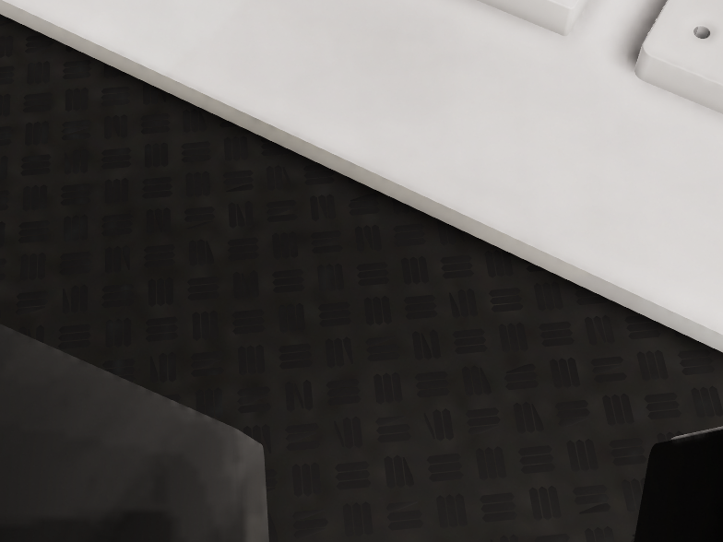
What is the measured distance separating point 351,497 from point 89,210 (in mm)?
82

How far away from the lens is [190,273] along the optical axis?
0.726ft

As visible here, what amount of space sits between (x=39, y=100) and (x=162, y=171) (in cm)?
3.4

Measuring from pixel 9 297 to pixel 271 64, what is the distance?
7.3 centimetres

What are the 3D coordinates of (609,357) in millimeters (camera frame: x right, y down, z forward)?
(47, 16, 211)

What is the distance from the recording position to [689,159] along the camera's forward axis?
225 millimetres

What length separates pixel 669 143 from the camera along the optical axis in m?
0.227

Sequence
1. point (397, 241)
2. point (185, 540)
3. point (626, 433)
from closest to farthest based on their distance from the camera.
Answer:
1. point (185, 540)
2. point (626, 433)
3. point (397, 241)

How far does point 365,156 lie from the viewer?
226 mm

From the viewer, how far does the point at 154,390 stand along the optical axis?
0.686 ft

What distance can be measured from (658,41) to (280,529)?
12.5 cm

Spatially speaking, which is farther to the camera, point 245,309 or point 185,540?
point 245,309

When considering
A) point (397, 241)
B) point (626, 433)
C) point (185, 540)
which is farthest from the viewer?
point (397, 241)

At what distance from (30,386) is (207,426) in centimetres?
2.6

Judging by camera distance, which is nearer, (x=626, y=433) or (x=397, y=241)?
(x=626, y=433)

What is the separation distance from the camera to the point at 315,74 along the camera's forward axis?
0.776 ft

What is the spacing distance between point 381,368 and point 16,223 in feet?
0.268

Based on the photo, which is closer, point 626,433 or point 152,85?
point 626,433

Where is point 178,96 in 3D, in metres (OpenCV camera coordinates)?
(-0.040, -0.038, 0.241)

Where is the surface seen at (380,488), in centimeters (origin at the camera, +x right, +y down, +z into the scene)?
(0.3, 3.9, 19.9)

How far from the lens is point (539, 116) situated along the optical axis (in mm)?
230

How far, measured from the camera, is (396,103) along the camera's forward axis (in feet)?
0.762

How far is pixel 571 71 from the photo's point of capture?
0.236 m
